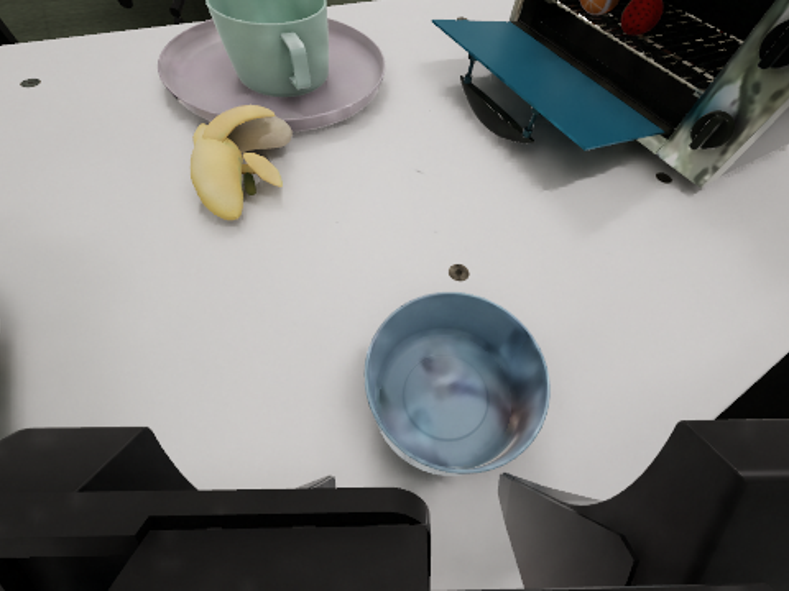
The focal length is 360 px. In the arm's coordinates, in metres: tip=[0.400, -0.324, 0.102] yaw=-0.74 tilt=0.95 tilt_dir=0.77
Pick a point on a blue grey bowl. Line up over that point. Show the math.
Blue grey bowl: pixel (470, 407)
Where the gripper would land: (406, 494)
Gap right in the picture ≈ 0.045 m
Gap up in the picture ≈ 0.053 m
Picture right, in the arm's axes = (cos(yaw), sin(yaw)) = (cos(-0.74), sin(-0.74)) = (0.738, -0.674)
Picture up, in the arm's axes = (-sin(yaw), cos(yaw)) = (0.674, 0.738)
Move = gap right · picture right + gap up · picture up = 0.045 · (0.738, -0.674) + 0.053 · (0.674, 0.738) = (0.069, 0.009) m
Goal = tip + move = (0.400, -0.324) + (0.069, 0.009) = (0.469, -0.315) m
Distance to move = √(0.069² + 0.009²) = 0.070 m
Lined up before moving (within 0.02 m)? 0.070 ≥ 0.02, so no
